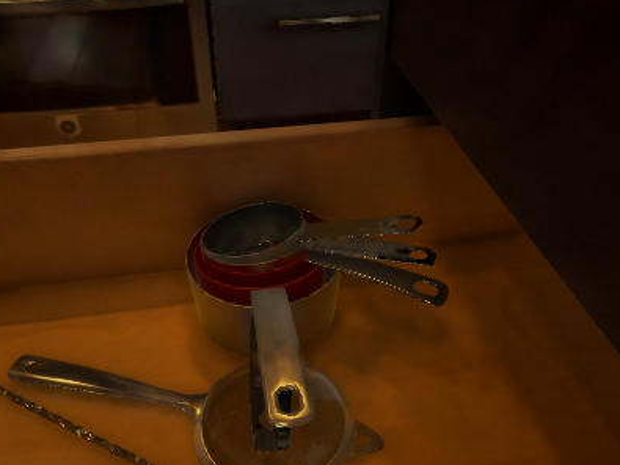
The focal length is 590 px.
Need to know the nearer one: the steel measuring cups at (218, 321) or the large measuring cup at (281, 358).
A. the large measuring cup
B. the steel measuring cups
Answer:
A. the large measuring cup
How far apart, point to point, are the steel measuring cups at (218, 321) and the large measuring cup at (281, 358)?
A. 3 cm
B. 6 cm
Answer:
B. 6 cm
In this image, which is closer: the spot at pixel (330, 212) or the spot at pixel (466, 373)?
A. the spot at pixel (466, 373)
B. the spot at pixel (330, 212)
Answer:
A. the spot at pixel (466, 373)
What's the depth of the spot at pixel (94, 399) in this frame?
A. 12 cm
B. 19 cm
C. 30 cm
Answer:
C. 30 cm
